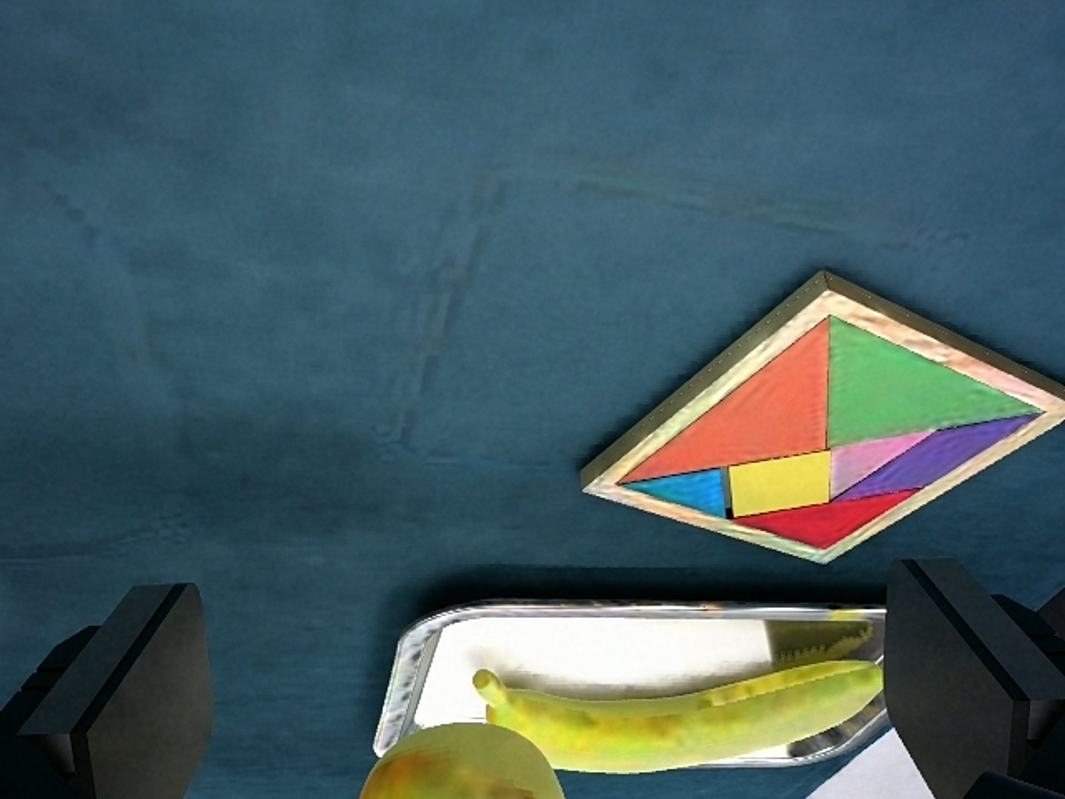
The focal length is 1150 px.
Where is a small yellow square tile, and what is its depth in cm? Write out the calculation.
Pixel: (786, 480)
Edges: (730, 490), (830, 474)
Size in the image = √((830 - 730)² + (490 - 474)²) = 101 px
Real size ≈ 3.5 cm
Distance from the camera = focal length · real size / size in the image = 1150 · 3.5 / 101 = 39.9 cm
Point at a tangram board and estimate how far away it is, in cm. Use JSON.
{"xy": [684, 406], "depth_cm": 36.5}
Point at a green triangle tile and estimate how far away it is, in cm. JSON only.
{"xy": [881, 392], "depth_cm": 36.6}
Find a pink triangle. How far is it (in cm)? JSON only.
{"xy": [849, 463], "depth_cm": 39.9}
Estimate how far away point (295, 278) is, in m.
0.317
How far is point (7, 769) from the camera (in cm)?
9.9
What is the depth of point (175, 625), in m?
0.133
